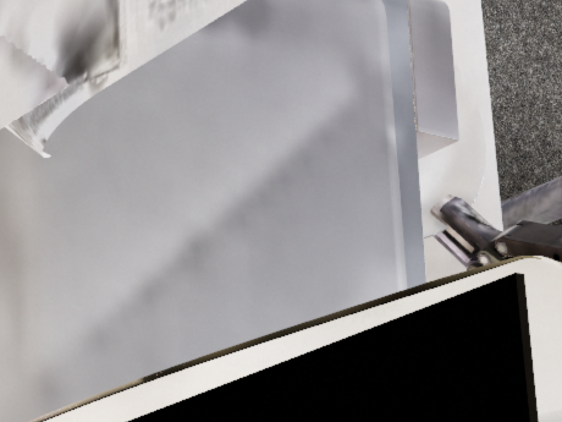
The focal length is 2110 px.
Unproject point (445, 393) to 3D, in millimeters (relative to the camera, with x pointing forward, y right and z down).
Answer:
(554, 43, 48)

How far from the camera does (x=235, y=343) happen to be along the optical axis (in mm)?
929

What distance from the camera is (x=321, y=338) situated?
624mm

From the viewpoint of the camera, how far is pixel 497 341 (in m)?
0.54

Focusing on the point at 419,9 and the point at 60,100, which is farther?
the point at 419,9

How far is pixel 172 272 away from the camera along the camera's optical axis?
92.0 centimetres

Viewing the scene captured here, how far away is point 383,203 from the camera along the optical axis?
1005 mm

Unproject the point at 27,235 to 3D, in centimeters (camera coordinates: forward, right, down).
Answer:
(88.1, -10.6, 1.0)

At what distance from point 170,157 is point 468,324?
0.40 metres

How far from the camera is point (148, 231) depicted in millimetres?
918

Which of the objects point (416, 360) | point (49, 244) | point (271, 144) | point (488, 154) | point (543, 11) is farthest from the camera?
point (543, 11)

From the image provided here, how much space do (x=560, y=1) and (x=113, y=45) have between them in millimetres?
2227

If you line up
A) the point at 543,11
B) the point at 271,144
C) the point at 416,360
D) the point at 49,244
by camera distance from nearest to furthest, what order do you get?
the point at 416,360, the point at 49,244, the point at 271,144, the point at 543,11

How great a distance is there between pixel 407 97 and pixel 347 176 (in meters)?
0.07

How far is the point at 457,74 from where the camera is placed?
134.7 cm

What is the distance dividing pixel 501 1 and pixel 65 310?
2.00 m

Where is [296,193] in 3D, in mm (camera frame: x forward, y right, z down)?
(975, 7, -8)

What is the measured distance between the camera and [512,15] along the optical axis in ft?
9.27

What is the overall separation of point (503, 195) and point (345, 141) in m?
1.74

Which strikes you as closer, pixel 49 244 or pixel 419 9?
pixel 49 244

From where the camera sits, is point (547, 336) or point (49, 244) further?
point (49, 244)

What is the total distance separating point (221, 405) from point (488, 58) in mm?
2172

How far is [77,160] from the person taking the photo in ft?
2.97
